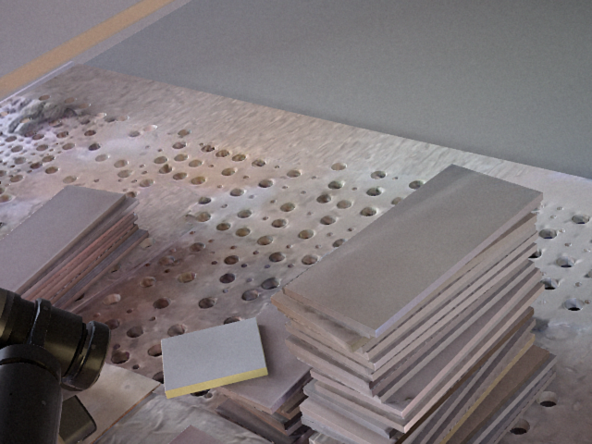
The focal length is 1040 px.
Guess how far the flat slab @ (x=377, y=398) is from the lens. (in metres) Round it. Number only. 1.1
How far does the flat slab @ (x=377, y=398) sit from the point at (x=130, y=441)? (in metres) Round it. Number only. 0.3
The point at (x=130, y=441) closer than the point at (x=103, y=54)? yes
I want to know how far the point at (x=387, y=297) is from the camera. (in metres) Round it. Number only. 1.0
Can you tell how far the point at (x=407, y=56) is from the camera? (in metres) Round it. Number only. 2.1
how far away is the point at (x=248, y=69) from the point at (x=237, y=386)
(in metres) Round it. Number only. 1.1
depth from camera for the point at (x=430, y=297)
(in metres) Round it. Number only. 1.0
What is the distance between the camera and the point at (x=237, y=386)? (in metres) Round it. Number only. 1.2
